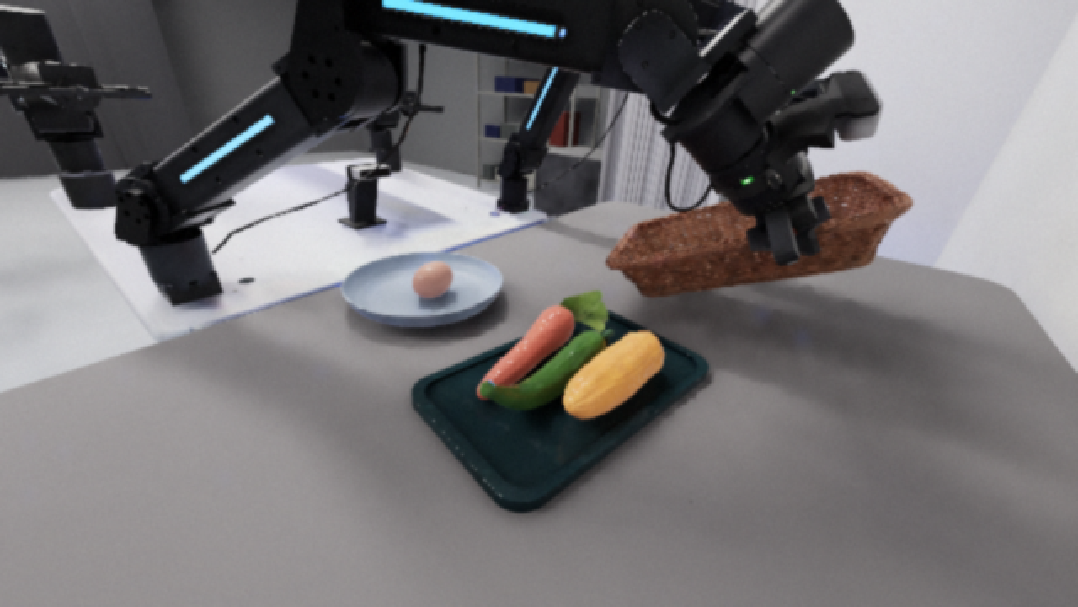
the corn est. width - 4.3 cm
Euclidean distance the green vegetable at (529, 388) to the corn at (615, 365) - 7.4 cm
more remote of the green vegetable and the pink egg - The pink egg
